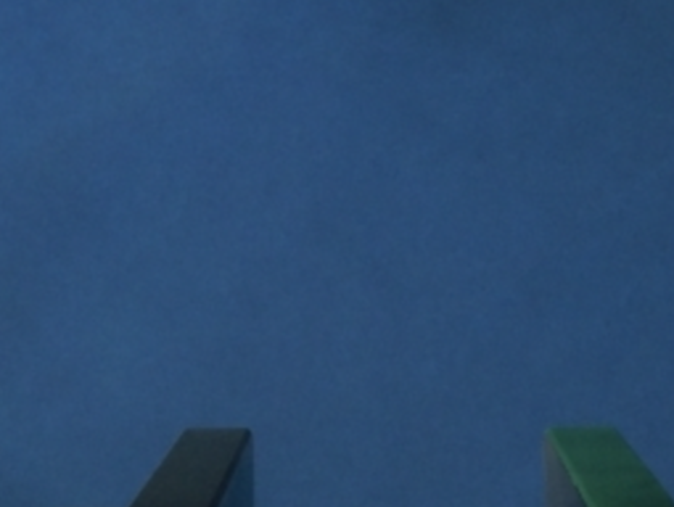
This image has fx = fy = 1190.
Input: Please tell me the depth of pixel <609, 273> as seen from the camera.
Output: 238 millimetres
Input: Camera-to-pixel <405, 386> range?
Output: 242 millimetres
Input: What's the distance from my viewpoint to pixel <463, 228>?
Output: 238 millimetres
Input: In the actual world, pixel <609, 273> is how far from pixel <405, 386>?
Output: 47 millimetres
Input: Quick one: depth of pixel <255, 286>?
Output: 241 millimetres
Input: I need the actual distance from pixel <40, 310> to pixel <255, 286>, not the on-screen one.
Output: 44 millimetres
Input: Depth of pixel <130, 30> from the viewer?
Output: 237 millimetres
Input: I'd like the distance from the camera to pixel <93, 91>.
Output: 238 millimetres
